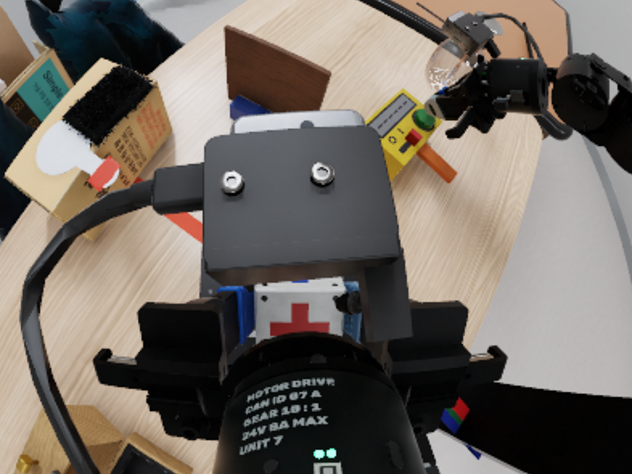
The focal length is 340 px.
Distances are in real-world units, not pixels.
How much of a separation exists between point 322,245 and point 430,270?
0.363 metres

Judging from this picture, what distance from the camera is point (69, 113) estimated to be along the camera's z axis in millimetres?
260

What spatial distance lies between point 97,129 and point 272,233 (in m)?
0.290

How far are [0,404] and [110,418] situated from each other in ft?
0.549

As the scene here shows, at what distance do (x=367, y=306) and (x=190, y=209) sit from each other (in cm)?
5.0

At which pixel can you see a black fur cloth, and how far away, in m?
(118, 103), 0.272 m

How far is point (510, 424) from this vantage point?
298 mm

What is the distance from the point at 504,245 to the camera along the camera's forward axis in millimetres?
437

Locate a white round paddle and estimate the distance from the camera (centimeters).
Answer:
[61,153], 25.6 centimeters

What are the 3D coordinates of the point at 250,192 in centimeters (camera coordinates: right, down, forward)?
(-1.4, -1.0, 7.3)

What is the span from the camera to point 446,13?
1.865ft

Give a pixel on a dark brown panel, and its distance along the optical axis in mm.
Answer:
[251,55], 319 mm

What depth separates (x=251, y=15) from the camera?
18.79 inches

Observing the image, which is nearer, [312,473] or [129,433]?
[312,473]

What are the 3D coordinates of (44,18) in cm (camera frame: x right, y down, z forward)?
(-30.8, -26.2, 24.6)

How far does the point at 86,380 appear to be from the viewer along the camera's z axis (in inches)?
11.48

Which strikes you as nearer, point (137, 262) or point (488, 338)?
point (137, 262)

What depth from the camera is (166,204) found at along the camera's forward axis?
7.7 centimetres

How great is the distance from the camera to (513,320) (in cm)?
126.9

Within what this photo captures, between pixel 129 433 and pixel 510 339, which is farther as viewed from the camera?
pixel 510 339
